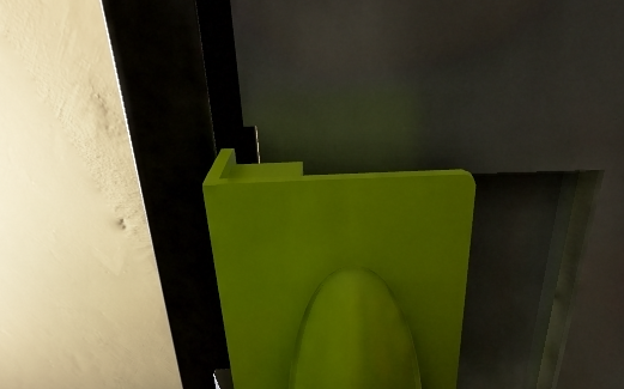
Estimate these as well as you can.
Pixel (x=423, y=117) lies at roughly 9 centimeters from the camera.
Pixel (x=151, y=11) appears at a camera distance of 8 centimeters.
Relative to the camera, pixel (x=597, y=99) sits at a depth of 9 centimeters.
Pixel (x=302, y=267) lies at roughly 7 centimeters from the camera.
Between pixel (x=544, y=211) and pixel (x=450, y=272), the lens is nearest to pixel (x=450, y=272).
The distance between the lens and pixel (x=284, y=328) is 8 centimeters.
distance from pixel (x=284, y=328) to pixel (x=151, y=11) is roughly 5 centimeters
